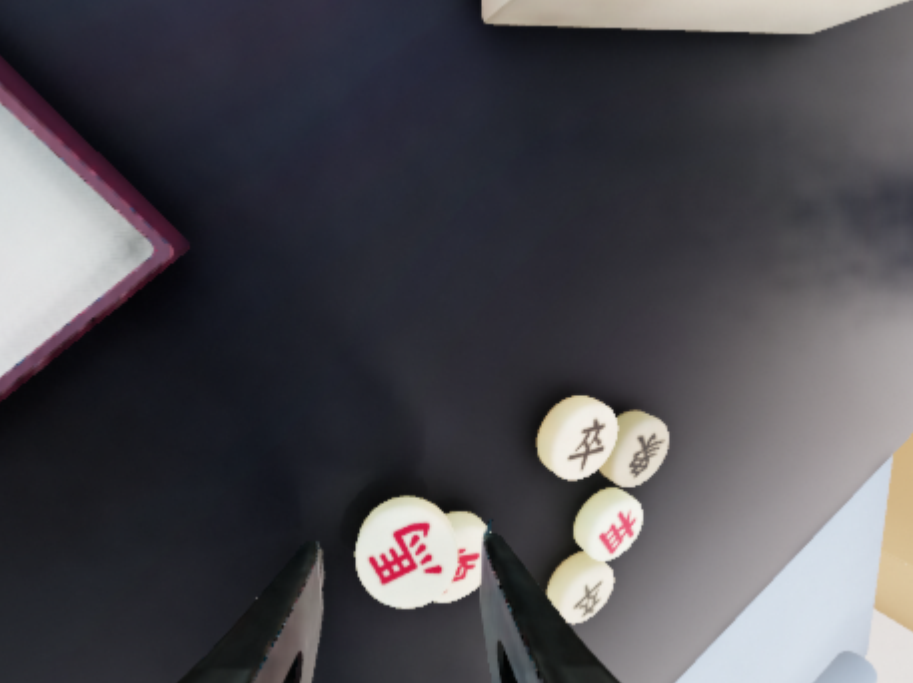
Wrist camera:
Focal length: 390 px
[request] fingers -> the spot at pixel (206,242): lateral, vertical, depth?
[reply] 37 mm to the left, 69 mm up, 11 mm forward
[request] Along the gripper's pointing direction, how far is the fingertip plane from the spot at pixel (548,476)?
[reply] About 41 mm
[request] is the spot at pixel (548,476) left of the jaws
Return a boolean.
[reply] False
